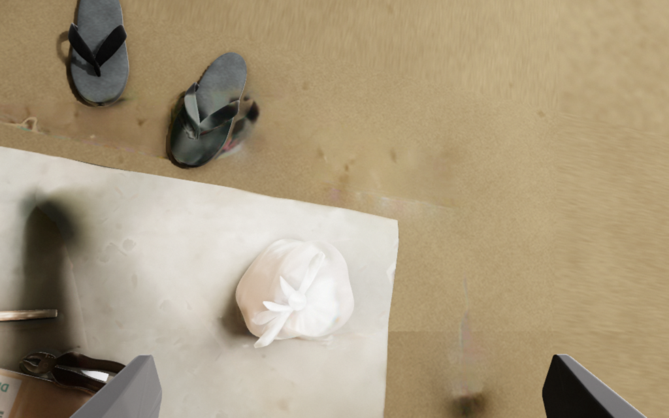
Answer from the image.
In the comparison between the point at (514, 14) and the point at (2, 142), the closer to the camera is the point at (2, 142).
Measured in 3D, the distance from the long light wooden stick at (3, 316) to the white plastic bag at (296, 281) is 43.5 centimeters.
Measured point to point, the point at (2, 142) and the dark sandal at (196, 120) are 36.6 centimeters apart.
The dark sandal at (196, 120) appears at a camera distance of 105.7 centimeters.
